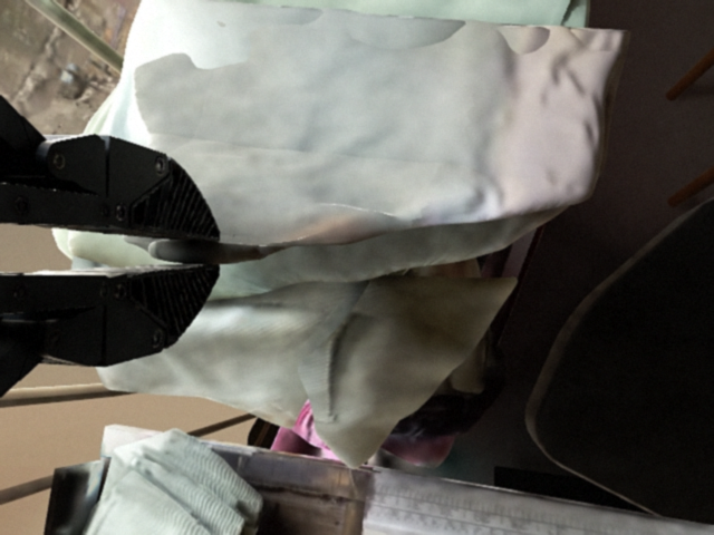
The camera is separated from pixel (x=616, y=483) by 75 cm.
The depth offset of the garment at pixel (x=383, y=336) relative to pixel (x=95, y=361) is 14 cm.
Pixel (x=495, y=95) appears at a camera distance of 23 cm.
distance from the garment at pixel (x=383, y=336) to pixel (x=616, y=483) is roughly 71 cm
The camera sees pixel (x=212, y=472) at a depth of 36 cm.
Looking at pixel (x=305, y=139) and pixel (x=183, y=434), the camera sits closer to pixel (x=305, y=139).
The depth of pixel (x=172, y=68) is 29 cm.
